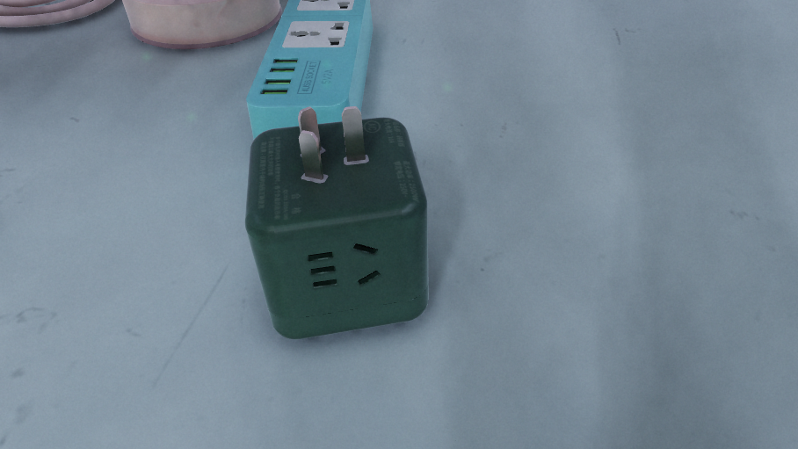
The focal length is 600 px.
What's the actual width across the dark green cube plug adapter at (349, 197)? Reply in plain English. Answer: Approximately 0.056 meters.
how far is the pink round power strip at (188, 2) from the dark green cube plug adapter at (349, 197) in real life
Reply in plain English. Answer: roughly 0.257 meters
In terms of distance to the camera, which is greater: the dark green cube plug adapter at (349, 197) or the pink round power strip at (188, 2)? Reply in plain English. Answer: I think the pink round power strip.
